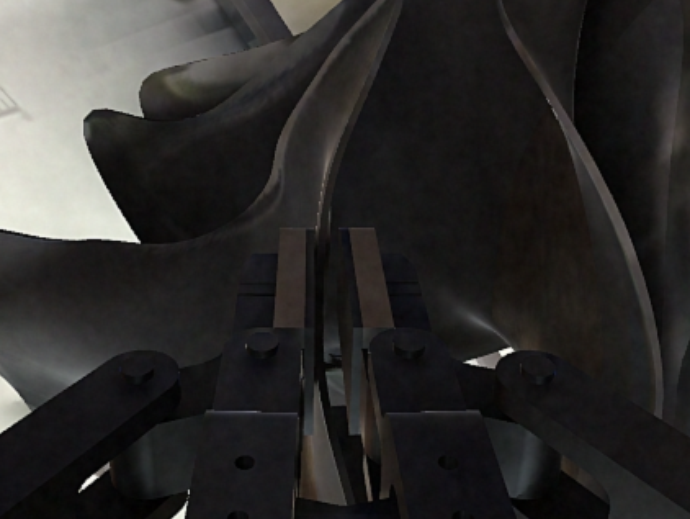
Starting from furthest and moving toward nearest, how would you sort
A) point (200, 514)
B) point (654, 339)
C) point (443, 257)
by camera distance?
point (443, 257) → point (654, 339) → point (200, 514)

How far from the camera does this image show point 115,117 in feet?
0.851

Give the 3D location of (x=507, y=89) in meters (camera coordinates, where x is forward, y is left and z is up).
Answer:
(0.217, -0.039, 0.041)

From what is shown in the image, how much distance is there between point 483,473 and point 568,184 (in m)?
0.098

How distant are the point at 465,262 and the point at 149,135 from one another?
99mm

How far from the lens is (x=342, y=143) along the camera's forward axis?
0.595 ft

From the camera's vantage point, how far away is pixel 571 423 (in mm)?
125

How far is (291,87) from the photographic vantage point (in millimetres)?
250

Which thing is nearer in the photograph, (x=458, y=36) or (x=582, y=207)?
(x=582, y=207)

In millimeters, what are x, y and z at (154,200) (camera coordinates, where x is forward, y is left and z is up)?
(273, 58, 18)

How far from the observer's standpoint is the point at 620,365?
177mm

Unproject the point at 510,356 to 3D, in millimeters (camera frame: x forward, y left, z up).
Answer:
(138, -25, -14)

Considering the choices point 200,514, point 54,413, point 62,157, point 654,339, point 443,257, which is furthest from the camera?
point 62,157

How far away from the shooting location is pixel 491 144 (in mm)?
221

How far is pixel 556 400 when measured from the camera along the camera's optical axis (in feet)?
0.424

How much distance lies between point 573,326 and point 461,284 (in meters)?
0.058

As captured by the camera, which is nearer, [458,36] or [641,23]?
[641,23]

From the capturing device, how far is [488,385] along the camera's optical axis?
0.140 meters

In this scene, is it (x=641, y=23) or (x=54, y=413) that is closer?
(x=54, y=413)

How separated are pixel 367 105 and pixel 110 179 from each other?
0.273 ft

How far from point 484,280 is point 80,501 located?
0.126m

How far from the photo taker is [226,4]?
10.93 inches

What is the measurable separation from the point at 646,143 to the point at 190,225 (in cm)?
14.7
